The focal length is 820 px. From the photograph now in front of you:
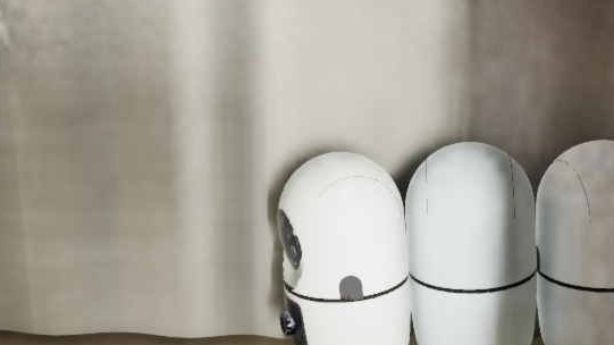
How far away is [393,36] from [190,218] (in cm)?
15.6

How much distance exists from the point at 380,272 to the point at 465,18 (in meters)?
0.147

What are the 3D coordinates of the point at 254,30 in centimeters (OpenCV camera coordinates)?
(-2.8, -7.8, 45.0)

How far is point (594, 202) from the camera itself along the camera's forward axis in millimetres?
399

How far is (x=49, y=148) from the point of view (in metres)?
0.470

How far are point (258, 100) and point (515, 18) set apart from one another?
5.80 inches

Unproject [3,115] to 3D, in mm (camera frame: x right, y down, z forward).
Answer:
(-171, -32, 467)

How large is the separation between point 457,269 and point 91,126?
221mm

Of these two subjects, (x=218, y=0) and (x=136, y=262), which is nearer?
(x=218, y=0)

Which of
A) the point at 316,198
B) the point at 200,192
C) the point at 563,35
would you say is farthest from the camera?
the point at 200,192

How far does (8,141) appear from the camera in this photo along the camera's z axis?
47.1 cm

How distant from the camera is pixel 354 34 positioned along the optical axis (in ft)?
1.481

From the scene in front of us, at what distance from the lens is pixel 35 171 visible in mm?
473

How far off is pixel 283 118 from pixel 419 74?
7.9 centimetres

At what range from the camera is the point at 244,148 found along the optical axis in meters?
0.470

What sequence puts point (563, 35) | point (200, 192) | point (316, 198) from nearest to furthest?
point (316, 198), point (563, 35), point (200, 192)

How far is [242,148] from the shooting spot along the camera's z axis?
0.470 metres

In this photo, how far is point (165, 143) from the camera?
1.527 ft

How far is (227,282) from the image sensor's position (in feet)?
1.611

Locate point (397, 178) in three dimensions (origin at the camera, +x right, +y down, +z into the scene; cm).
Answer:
(5.2, 0.4, 46.6)

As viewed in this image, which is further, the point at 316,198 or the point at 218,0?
the point at 218,0

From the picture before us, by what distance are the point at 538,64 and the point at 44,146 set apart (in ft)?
0.918
